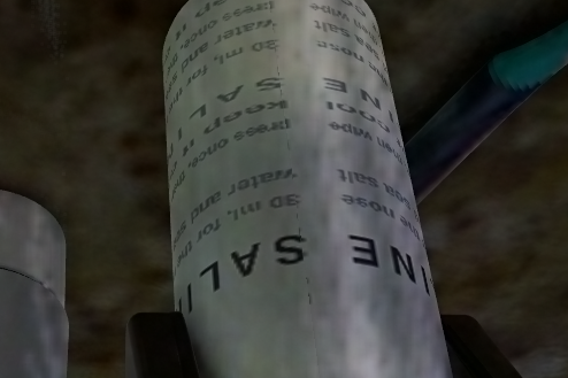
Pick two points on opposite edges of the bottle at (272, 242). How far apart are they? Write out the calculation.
Actual size ~ 3.3 cm
Opposite edges: (172, 264), (417, 212)
Size in pixels = sqrt((417 - 172)**2 + (264 - 212)**2) = 250 px
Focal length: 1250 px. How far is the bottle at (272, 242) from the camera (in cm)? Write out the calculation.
Depth = focal length * actual size / size in pixels = 1250 * 3.3 / 250 = 16.5 cm
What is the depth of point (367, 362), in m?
0.144
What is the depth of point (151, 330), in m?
0.158
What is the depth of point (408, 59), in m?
0.224
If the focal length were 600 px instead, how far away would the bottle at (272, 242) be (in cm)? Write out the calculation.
Depth = focal length * actual size / size in pixels = 600 * 3.3 / 250 = 7.9 cm
